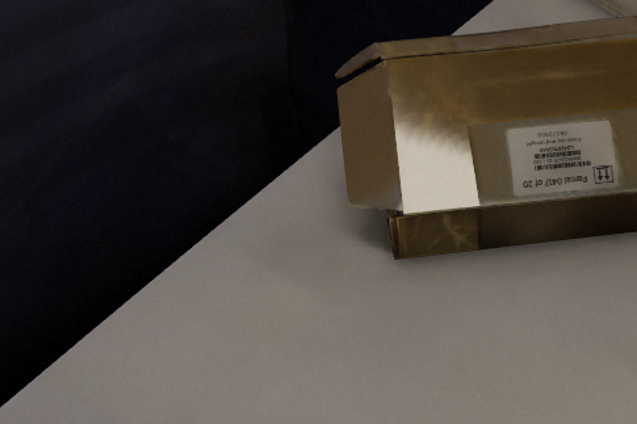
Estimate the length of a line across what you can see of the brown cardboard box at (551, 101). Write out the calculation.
True size ~ 16.1 cm
Endpoints: (543, 25), (567, 240)
Apparent size = sqrt((567 - 543)**2 + (240 - 25)**2) = 216 px
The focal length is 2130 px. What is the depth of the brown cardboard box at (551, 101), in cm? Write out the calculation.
Depth = focal length * true size / apparent size = 2130 * 16.1 / 216 = 158.8 cm
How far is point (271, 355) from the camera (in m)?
1.50
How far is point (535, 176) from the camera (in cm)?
153.1
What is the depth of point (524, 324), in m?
1.51
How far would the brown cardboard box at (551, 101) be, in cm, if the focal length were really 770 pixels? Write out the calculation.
Depth = focal length * true size / apparent size = 770 * 16.1 / 216 = 57.4 cm
